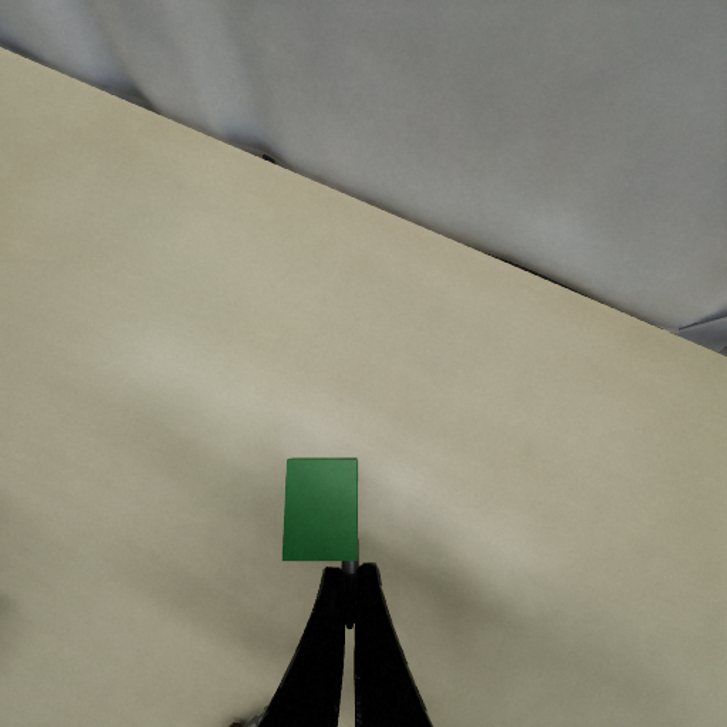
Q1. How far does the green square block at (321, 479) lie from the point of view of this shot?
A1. 10.0 cm

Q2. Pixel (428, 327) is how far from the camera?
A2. 23.4 cm

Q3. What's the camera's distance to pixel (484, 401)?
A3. 22.4 cm

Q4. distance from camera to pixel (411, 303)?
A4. 23.8 cm

